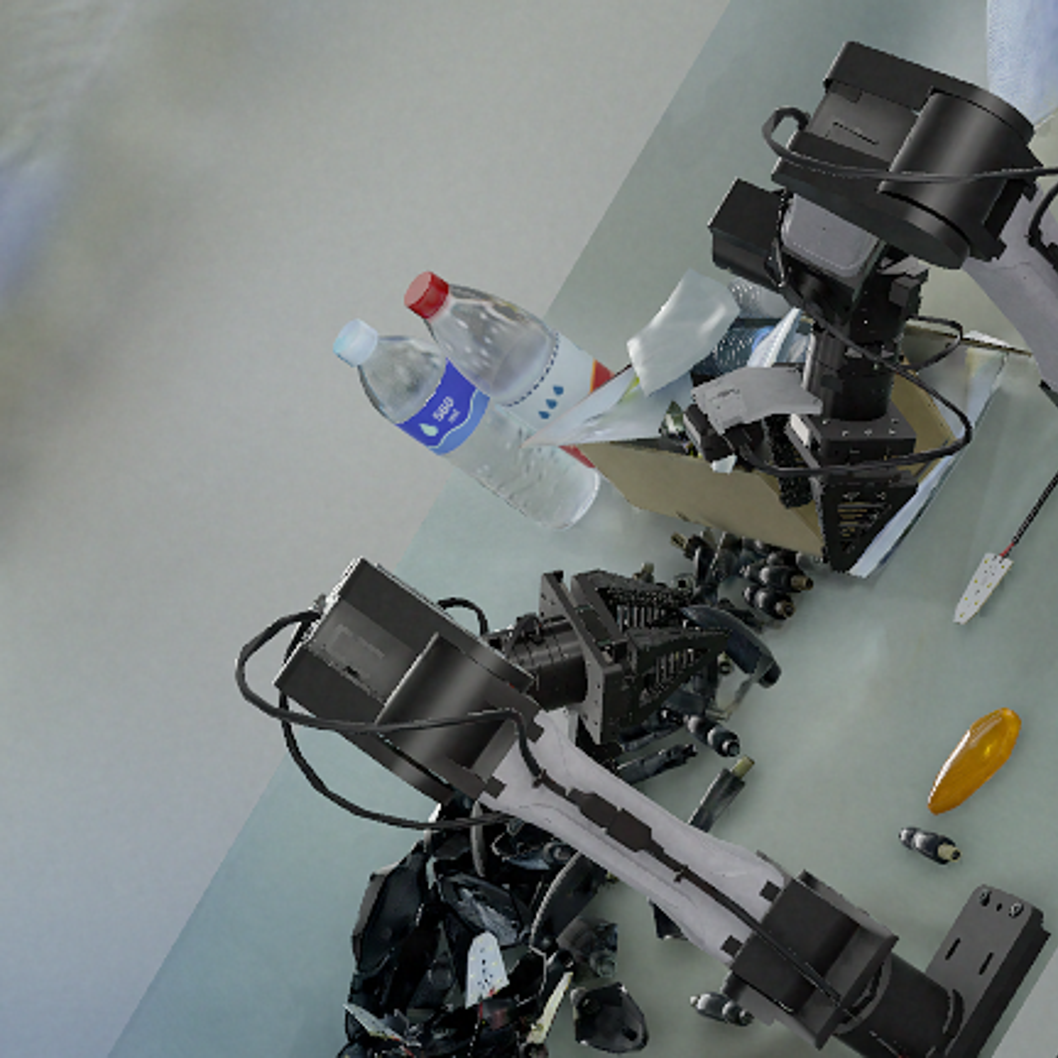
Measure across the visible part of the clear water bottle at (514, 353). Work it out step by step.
Actual size ≈ 6.6 cm
Edge pixels: (485, 393), (540, 318)
Apparent size = √((540 − 485)² + (393 − 318)²) = 93 px
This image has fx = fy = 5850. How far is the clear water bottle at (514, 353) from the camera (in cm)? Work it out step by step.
Depth = focal length × actual size ÷ apparent size = 5850 × 6.6 ÷ 93 = 415.2 cm
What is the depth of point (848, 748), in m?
3.806
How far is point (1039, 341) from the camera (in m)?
3.472
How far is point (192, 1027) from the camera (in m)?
4.257
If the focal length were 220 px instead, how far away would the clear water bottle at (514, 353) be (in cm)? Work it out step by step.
Depth = focal length × actual size ÷ apparent size = 220 × 6.6 ÷ 93 = 15.6 cm
